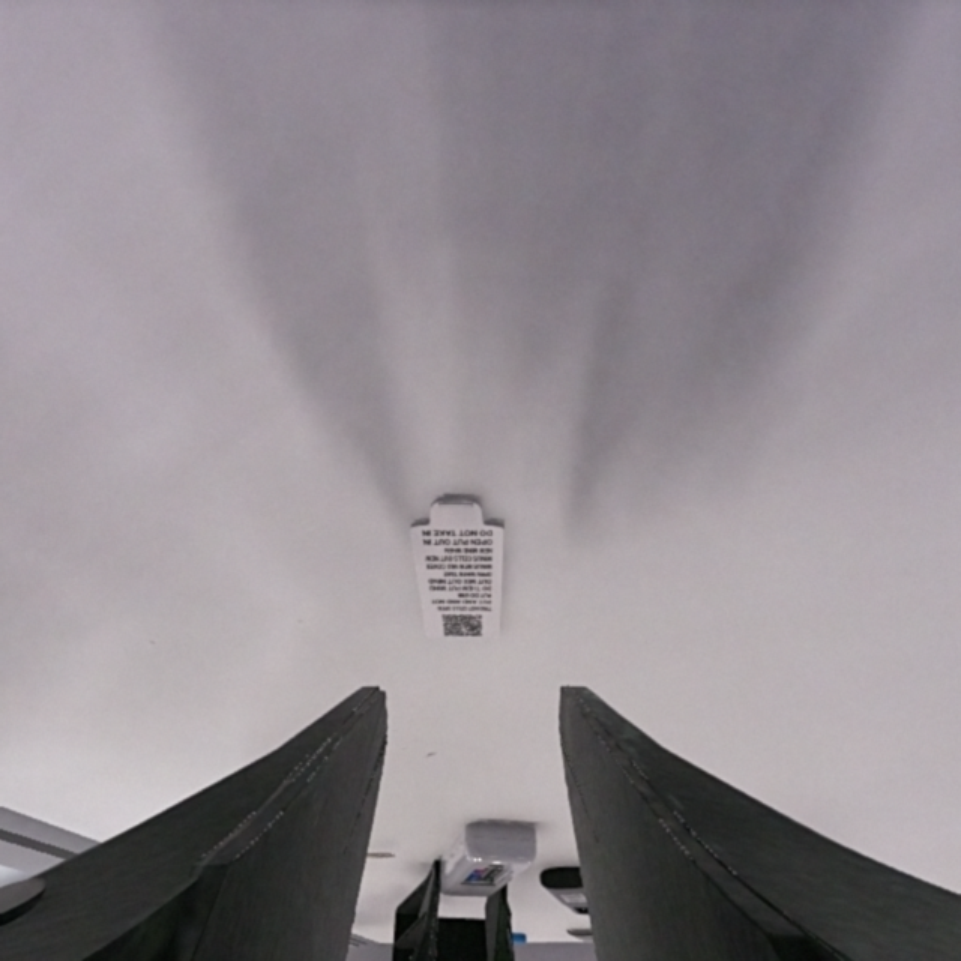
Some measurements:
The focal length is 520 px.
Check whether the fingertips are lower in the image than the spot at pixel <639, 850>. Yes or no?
no
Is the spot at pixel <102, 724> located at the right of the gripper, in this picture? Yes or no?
no
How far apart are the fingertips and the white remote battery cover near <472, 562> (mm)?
around 39 mm
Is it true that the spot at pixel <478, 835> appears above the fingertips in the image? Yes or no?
no
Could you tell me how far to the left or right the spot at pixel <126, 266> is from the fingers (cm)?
left by 5.8 cm
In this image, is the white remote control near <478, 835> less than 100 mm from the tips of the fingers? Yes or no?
no
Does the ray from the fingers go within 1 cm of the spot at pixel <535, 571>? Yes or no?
no
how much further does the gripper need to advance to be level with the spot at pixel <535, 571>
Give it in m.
around 0.042 m
